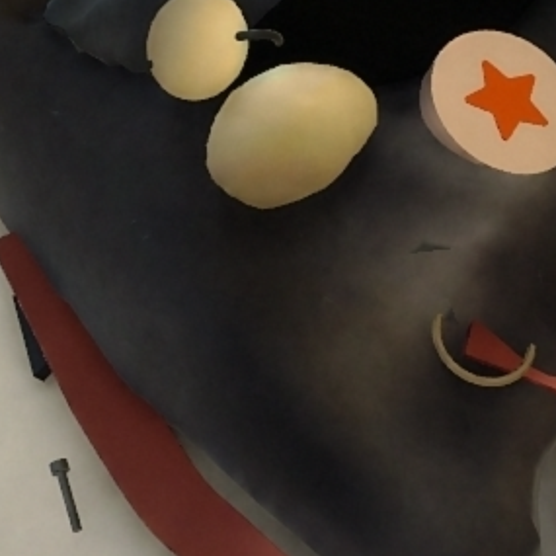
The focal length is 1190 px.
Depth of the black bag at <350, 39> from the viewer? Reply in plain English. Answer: Approximately 40.2 cm.
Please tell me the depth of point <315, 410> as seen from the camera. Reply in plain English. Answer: Approximately 39.4 cm.
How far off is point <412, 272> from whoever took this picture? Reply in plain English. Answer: Point <412, 272> sits about 40.5 cm away.
